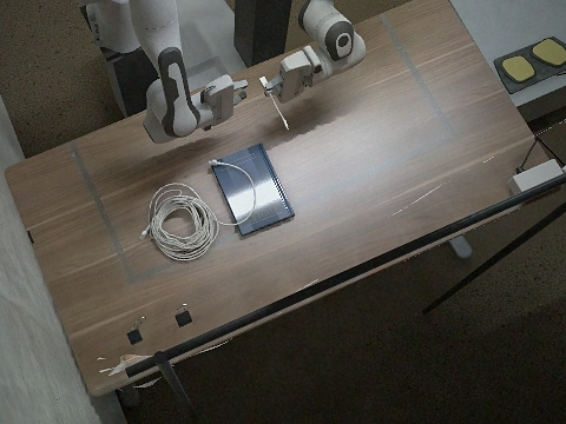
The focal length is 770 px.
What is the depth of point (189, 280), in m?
2.140
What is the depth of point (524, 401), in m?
2.834
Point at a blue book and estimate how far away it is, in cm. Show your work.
Position in the image: (268, 186)
Opposite edges: (236, 152), (268, 226)
Size in the image = √((268 − 236)² + (226 − 152)²) = 81 px
True size ≈ 24.2 cm
Depth = focal length × true size / size in the image = 770 × 24.2 / 81 = 230.0 cm
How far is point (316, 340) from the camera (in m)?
2.927
